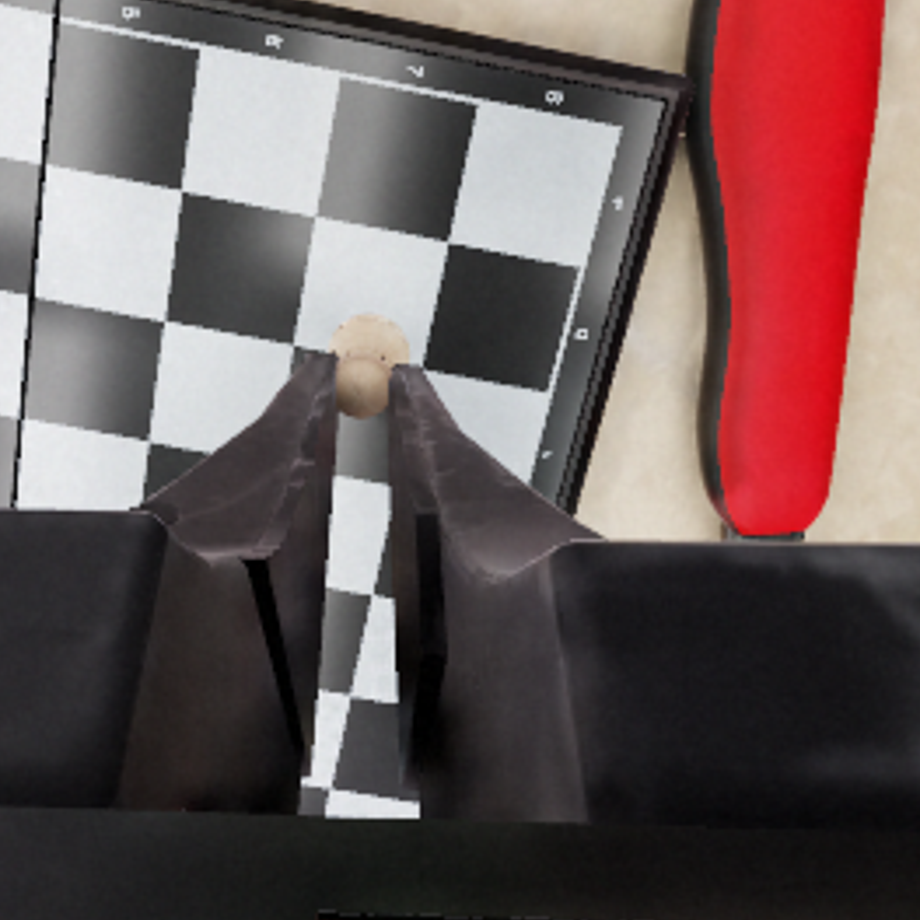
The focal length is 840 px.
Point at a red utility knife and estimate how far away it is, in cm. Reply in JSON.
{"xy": [802, 180], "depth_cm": 19.4}
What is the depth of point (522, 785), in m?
0.04
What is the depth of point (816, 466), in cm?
21.4
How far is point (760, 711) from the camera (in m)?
0.03
